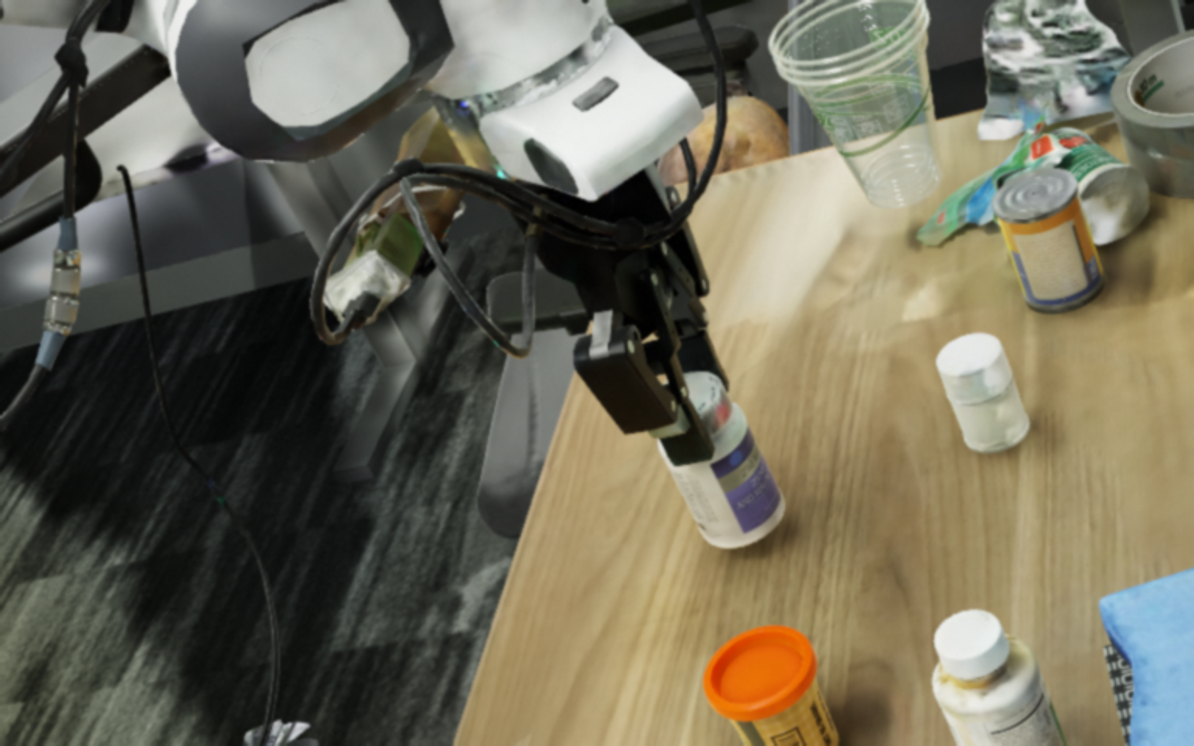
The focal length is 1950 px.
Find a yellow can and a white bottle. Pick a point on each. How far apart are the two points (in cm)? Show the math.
Yellow can: at (1057, 235), depth ≈ 103.0 cm
White bottle: at (737, 502), depth ≈ 97.0 cm
Difference in the image plane ≈ 22.1 cm
Depth difference = 103.0 - 97.0 = 6.0 cm
Distance = √(difference in the image plane² + depth difference²) = √(22.1² + 6.0²) = 22.9 cm
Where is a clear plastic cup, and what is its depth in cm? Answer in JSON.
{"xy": [894, 125], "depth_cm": 116.0}
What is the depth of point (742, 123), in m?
2.07
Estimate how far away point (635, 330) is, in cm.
87.7
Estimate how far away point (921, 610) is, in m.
0.92
